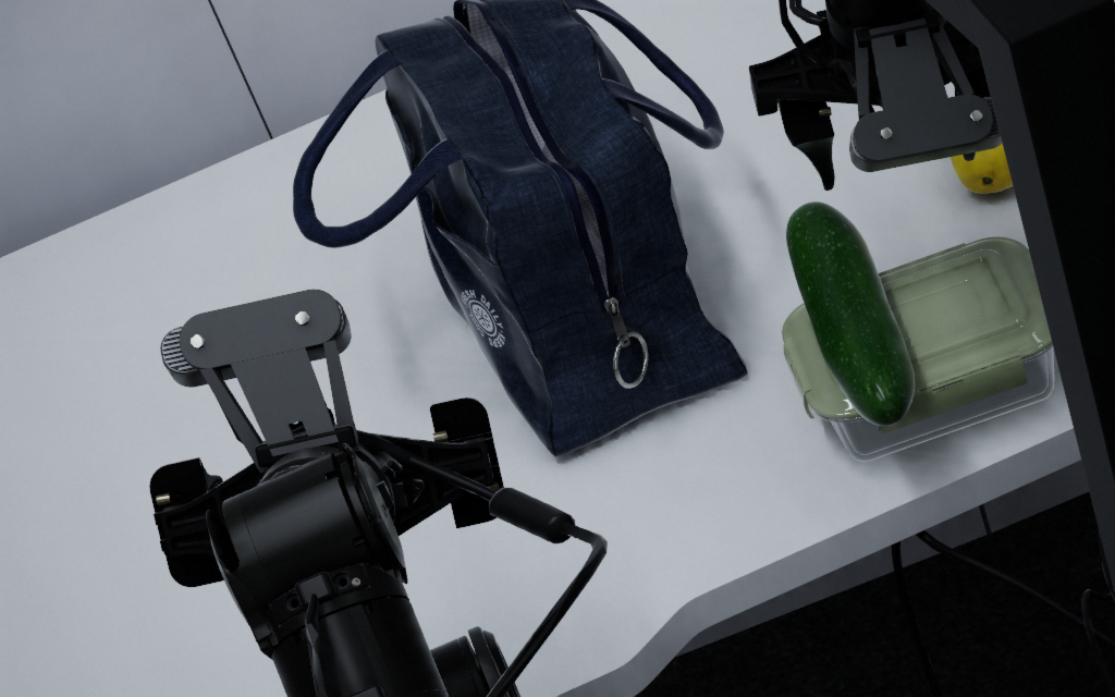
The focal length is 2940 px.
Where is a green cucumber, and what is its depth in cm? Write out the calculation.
Position in the image: (830, 272)
Opposite edges: (813, 327), (887, 299)
Size in the image = sqrt((887 - 813)^2 + (327 - 299)^2) = 79 px
Real size ≈ 4.2 cm
Distance = focal length * real size / size in the image = 2940 * 4.2 / 79 = 156.3 cm
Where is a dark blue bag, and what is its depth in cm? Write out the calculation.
Position in the image: (548, 221)
Opposite edges: (375, 48), (745, 374)
Size in the image = sqrt((745 - 375)^2 + (374 - 48)^2) = 493 px
Real size ≈ 28.4 cm
Distance = focal length * real size / size in the image = 2940 * 28.4 / 493 = 169.4 cm
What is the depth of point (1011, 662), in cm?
240.9
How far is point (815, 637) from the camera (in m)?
2.494
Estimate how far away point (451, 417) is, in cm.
130.3
